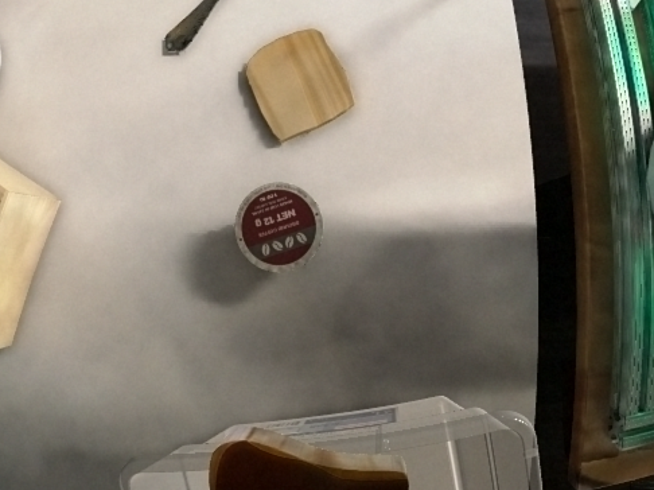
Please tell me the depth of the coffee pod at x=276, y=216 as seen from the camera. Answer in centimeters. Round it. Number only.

27

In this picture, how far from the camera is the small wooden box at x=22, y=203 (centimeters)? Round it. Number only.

28

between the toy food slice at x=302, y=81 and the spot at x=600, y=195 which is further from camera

spot at x=600, y=195

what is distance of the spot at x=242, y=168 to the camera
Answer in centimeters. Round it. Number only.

31

